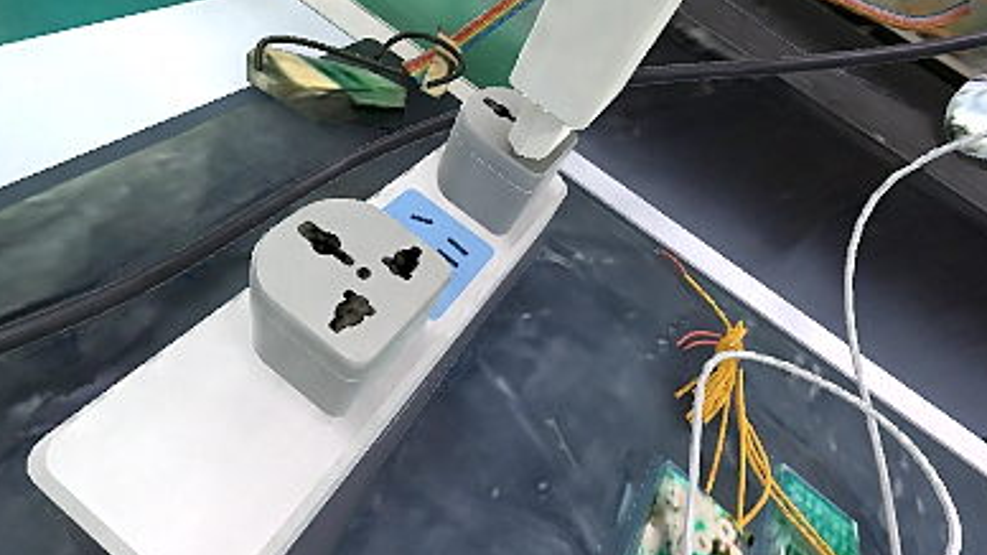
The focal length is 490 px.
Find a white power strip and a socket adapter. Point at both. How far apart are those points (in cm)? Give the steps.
White power strip: at (174, 495), depth ≈ 9.5 cm
Socket adapter: at (349, 309), depth ≈ 9.8 cm
Offset across the image ≈ 4.9 cm
Depth offset = 9.8 − 9.5 = 0.3 cm
Straight-line distance = √(offset across the image² + depth offset²) = √(4.9² + 0.3²) = 4.9 cm
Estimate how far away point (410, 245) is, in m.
0.11
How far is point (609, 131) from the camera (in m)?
0.26
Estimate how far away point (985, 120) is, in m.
0.22
